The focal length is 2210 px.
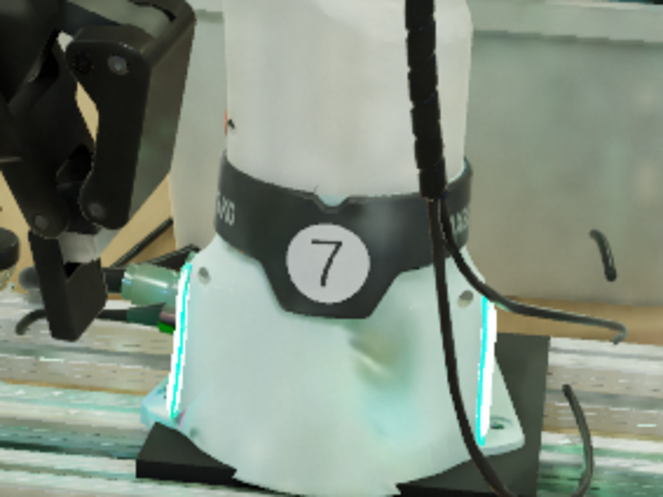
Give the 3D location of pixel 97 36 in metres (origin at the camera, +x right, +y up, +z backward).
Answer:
(-0.056, 0.051, -0.529)

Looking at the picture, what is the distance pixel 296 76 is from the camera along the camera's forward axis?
3.162ft

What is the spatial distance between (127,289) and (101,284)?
21.37 inches

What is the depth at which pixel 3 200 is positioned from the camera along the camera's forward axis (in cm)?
150.4

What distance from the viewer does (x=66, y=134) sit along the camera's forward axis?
1.877 feet

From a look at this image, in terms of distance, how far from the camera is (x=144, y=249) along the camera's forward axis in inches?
55.80

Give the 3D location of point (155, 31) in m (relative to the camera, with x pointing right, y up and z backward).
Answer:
(-0.042, 0.052, -0.532)

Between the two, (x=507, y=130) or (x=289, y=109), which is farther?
(x=507, y=130)

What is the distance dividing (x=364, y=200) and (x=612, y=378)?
0.841 ft

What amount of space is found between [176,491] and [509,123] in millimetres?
390

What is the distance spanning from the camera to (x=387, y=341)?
3.283 feet

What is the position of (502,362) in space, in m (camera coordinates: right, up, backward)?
(0.090, -0.060, -1.161)

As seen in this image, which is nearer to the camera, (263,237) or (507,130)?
(263,237)

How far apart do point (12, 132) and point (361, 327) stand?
45.5 centimetres

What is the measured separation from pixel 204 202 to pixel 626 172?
0.260 meters

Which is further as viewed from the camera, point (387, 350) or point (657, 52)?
point (657, 52)

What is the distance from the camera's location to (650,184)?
4.329 ft

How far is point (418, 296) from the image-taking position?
100.3 centimetres

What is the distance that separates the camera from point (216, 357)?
103.2 cm

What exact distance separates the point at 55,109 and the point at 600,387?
0.653m

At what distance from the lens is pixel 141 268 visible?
3.767ft
